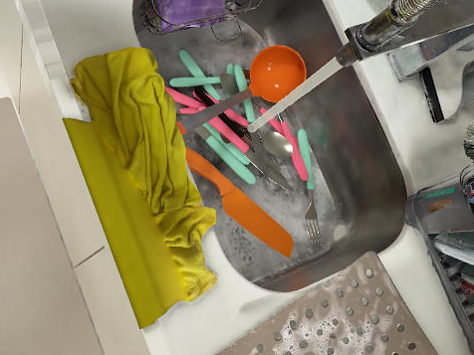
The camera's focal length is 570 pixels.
1. I'm curious how long the yellow cloth located at (126,162) is.
33.0 cm
2. Quick check: width of the yellow cloth located at (126,162)?
12.7 cm
3. Work out how far the yellow cloth located at (126,162) is from the camera's viewpoint.
71.4 cm
